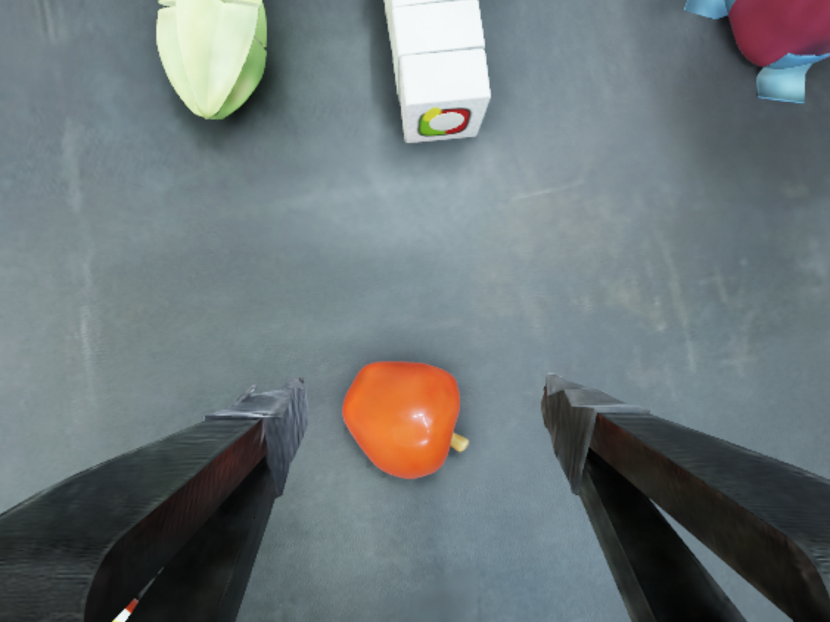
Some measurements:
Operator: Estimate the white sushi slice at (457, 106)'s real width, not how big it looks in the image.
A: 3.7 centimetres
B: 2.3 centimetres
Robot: A
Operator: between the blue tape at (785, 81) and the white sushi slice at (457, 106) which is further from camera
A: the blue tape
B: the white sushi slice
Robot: A
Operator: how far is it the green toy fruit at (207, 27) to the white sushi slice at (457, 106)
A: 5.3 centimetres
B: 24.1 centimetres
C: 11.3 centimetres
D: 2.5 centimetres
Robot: C
